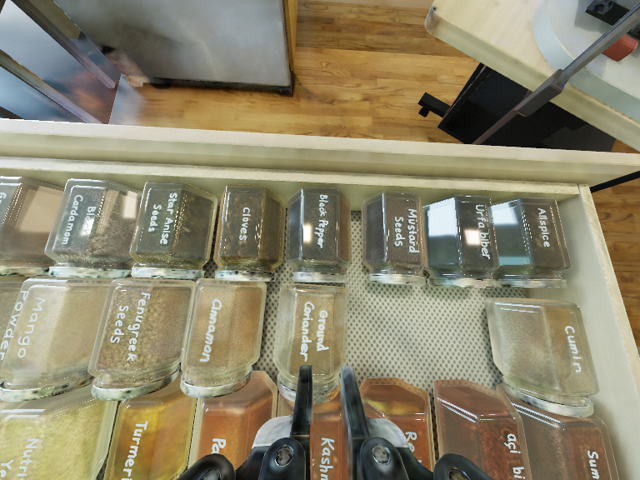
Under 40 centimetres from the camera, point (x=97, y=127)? yep
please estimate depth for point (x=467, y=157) 18.3 centimetres
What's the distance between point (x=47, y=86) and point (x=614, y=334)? 180.5 centimetres
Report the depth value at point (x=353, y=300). 25.5 centimetres
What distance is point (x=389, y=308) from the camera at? 25.5 centimetres
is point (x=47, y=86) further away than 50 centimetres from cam yep
